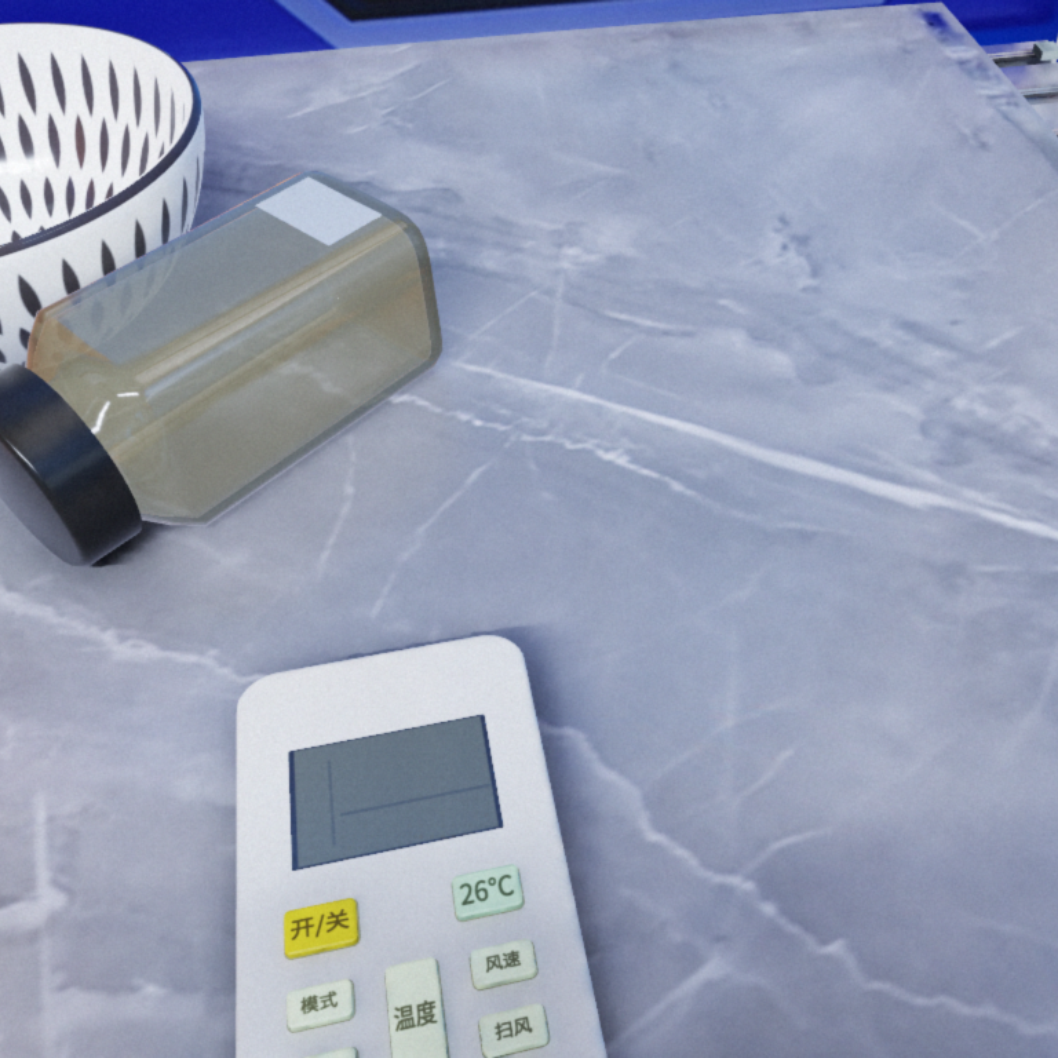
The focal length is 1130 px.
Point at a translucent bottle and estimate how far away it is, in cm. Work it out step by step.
Location: (190, 360)
Opposite edges: (179, 236), (323, 443)
Apparent span = sqrt((323 - 179)^2 + (443 - 236)^2) = 252 px
True span ≈ 5.6 cm
Distance = focal length * true span / apparent span = 1130 * 5.6 / 252 = 25.1 cm
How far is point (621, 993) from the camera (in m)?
0.187
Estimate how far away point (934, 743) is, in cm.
21.9
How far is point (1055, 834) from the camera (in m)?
0.207
